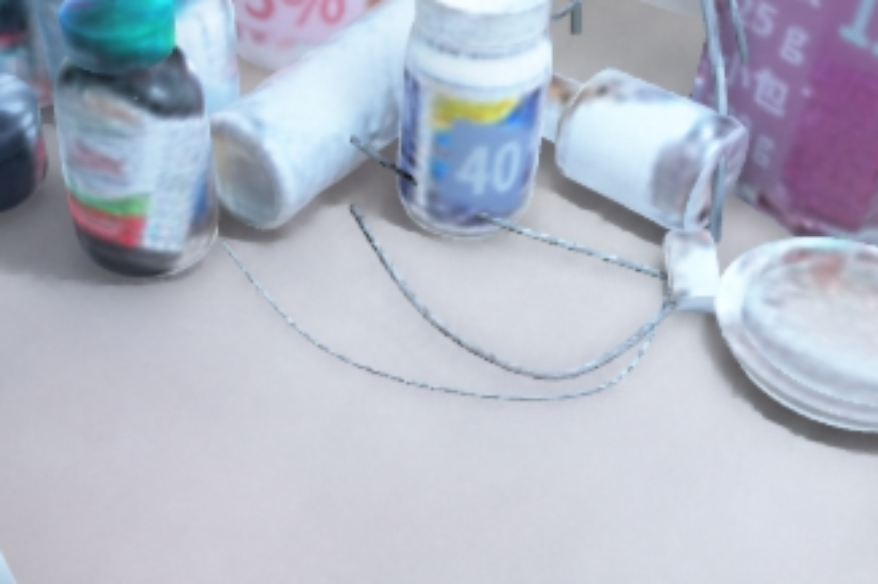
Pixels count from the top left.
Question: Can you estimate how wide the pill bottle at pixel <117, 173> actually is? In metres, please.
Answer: 0.058 metres

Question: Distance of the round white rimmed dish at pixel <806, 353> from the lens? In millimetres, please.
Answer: 424 millimetres

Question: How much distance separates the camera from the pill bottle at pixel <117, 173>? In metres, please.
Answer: 0.425 metres

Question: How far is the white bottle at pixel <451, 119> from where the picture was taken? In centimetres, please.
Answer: 44.4 centimetres

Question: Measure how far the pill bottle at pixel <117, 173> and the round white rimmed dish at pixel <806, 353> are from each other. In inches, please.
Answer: 10.7 inches

